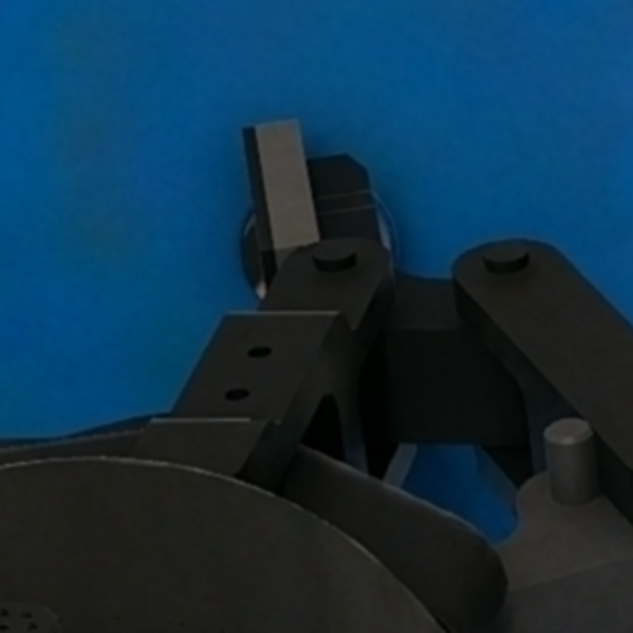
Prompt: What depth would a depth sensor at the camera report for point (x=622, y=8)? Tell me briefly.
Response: 21.5 inches, roughly.

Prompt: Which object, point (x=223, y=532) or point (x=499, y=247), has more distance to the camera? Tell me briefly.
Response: Point (x=499, y=247) is further.

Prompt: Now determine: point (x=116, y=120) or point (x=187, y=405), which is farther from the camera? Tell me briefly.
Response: Point (x=116, y=120) is the farther one.

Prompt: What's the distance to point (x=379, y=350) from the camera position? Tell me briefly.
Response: I'd estimate 19.3 inches.

